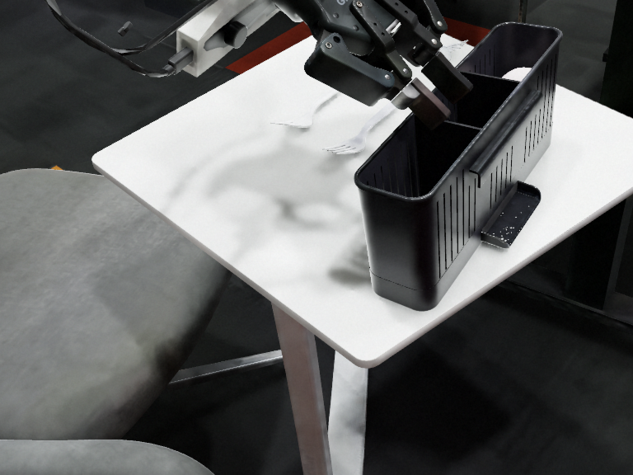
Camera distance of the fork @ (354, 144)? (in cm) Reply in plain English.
Relative to the camera, the fork @ (354, 144) sits at a depth of 73.1 centimeters.

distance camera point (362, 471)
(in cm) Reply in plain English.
Point (362, 471) lies at roughly 119.5 centimeters from the camera.

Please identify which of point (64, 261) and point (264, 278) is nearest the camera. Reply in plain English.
Measured from the camera, the closer of point (64, 261) and point (264, 278) is point (264, 278).

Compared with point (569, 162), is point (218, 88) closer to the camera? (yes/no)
no

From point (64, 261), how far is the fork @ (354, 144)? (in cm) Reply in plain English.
The estimated distance from the fork @ (354, 144) to point (64, 261) is 52.8 centimeters.

